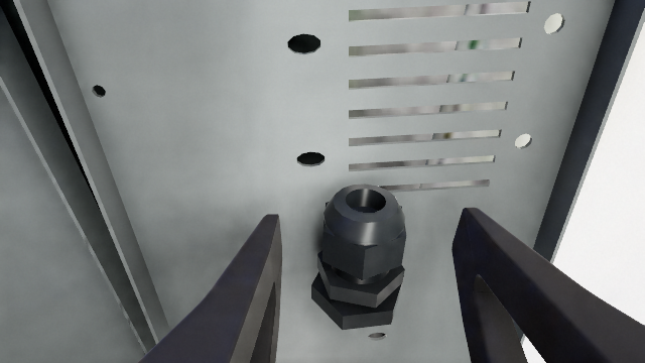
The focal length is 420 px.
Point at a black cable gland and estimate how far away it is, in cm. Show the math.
Pixel: (374, 290)
Edges: (350, 328), (373, 185)
Size in pixels = sqrt((373 - 350)^2 + (328 - 185)^2) = 145 px
Real size: about 3.4 cm
Distance from the camera = focal length * real size / size in pixels = 420 * 3.4 / 145 = 9.8 cm
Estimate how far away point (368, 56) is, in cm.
8.6
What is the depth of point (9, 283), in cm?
12.7
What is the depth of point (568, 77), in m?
0.091
